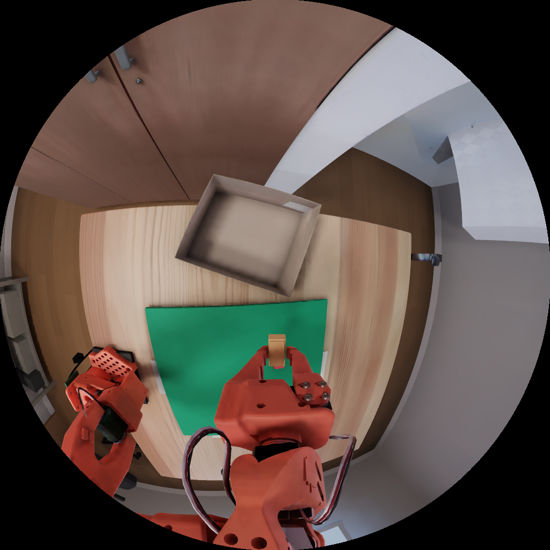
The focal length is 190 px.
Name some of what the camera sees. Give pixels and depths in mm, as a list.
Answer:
- cupboard (81, 187): 381 mm
- beige toy brick (276, 349): 165 mm
- open box (271, 255): 246 mm

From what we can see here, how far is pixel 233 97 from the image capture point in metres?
0.20

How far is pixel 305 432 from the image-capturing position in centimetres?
7.8

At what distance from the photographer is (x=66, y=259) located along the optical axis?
0.67m

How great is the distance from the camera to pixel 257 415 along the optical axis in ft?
0.25

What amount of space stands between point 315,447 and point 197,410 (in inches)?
9.50

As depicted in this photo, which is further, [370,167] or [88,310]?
[370,167]

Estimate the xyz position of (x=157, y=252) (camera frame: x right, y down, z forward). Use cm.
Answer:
(-15.1, -2.9, 21.0)

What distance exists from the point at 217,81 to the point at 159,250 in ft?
0.86

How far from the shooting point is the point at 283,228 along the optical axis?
246 millimetres

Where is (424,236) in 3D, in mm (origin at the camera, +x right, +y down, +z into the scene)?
(1382, -360, 1352)

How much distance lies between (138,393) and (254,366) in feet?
0.60

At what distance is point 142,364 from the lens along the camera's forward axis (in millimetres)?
216

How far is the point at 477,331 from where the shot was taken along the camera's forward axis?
910 millimetres

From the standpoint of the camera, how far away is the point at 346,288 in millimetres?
287

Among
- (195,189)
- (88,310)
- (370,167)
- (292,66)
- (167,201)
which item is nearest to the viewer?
(292,66)

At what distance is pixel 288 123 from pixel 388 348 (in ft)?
1.64
